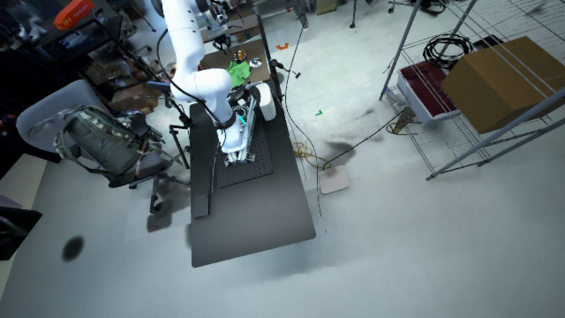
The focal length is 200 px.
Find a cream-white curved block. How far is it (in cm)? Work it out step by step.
Pixel: (259, 91)
Endpoints: (255, 83), (268, 119)
Span in the image = sqrt((268 - 255)**2 + (119 - 83)**2) = 38 px
Real span ~ 21.8 cm
Distance from the camera = focal length * real span / span in the image = 200 * 21.8 / 38 = 114.7 cm
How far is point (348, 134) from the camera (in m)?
1.859
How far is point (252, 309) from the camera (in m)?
1.436
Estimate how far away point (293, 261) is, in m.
1.512
